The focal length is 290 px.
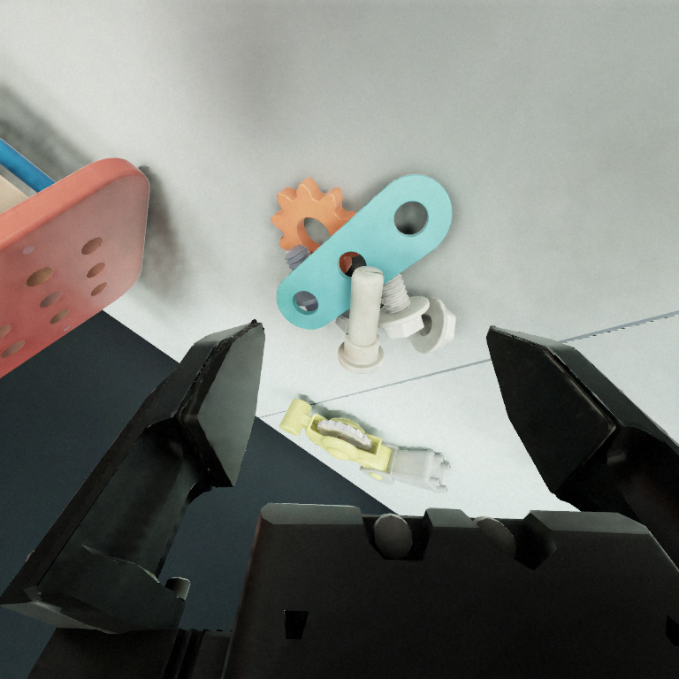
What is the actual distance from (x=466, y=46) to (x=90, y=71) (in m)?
0.19

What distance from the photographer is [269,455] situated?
0.54 meters

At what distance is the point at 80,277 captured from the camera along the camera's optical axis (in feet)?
0.69

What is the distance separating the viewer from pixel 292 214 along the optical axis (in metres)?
0.15

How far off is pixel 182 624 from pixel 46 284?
49.3cm

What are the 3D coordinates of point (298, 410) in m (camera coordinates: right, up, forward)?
(-0.048, -0.084, 0.337)

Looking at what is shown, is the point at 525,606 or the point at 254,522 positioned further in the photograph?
the point at 254,522

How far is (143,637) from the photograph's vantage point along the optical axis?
47mm

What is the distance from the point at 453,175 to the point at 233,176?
12.0cm

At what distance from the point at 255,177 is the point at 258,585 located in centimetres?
18.0

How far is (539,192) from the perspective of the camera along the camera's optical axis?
11.1cm

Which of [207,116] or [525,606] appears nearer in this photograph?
[525,606]

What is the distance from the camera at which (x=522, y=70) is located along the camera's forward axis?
0.09 m

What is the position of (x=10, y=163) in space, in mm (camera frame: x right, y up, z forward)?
(-234, 125, 204)

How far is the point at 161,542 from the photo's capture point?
0.05m

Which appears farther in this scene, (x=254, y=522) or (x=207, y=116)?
(x=254, y=522)

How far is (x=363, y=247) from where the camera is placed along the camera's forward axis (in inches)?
5.47
